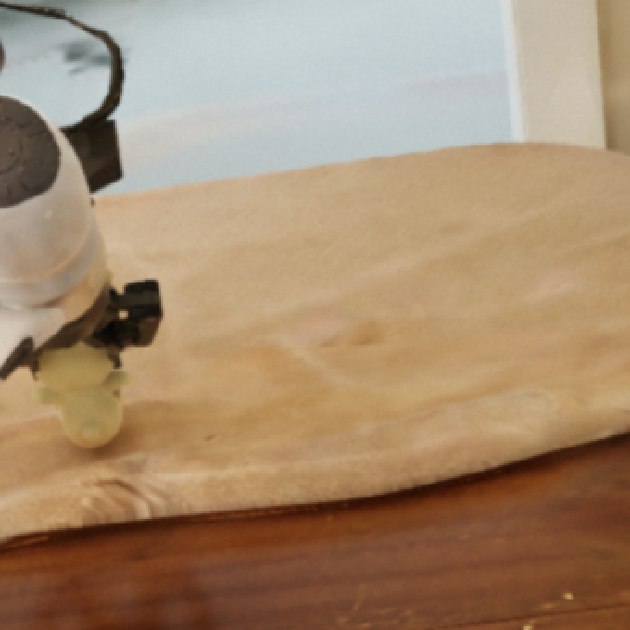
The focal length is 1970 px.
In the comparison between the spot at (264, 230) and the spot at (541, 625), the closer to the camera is the spot at (541, 625).
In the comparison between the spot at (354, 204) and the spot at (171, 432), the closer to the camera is the spot at (171, 432).
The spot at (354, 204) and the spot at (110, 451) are 46 centimetres apart.
